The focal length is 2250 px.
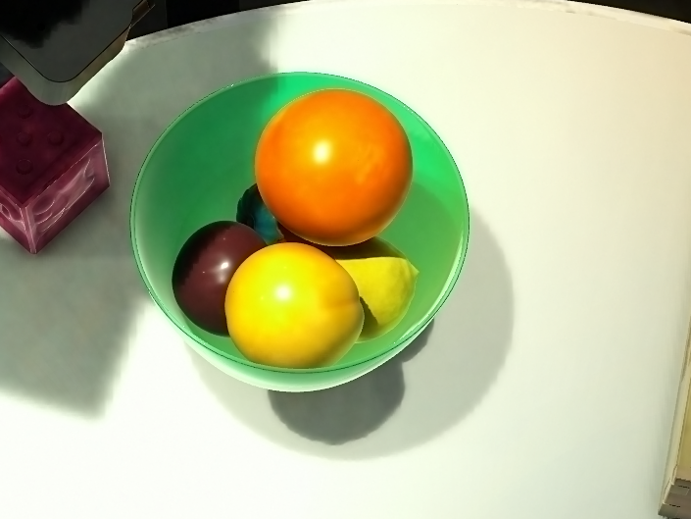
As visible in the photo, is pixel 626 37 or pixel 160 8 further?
pixel 160 8

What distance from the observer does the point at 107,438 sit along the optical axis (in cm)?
105.3

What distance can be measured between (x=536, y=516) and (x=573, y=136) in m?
0.20

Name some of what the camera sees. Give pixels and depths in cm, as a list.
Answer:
- yellow orange fruit [299,320]: 97.7 cm

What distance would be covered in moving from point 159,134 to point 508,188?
175 millimetres

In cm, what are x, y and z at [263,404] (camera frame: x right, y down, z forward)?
(-3.9, 6.8, 106.1)

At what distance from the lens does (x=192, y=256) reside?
1.03 metres

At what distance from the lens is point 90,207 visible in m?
1.10

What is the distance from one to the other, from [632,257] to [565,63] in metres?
0.11

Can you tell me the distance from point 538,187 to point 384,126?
0.13 meters

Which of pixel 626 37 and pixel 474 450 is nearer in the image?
pixel 474 450

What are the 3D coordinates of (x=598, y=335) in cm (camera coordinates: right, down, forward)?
(12.1, 3.6, 107.9)

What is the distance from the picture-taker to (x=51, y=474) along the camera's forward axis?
1045 millimetres

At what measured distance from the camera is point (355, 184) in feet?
3.27

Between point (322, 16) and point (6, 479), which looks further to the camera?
point (322, 16)

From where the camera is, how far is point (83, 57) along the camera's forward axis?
34.98 inches

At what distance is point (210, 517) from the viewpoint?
3.404 feet

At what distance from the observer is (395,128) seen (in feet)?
3.33
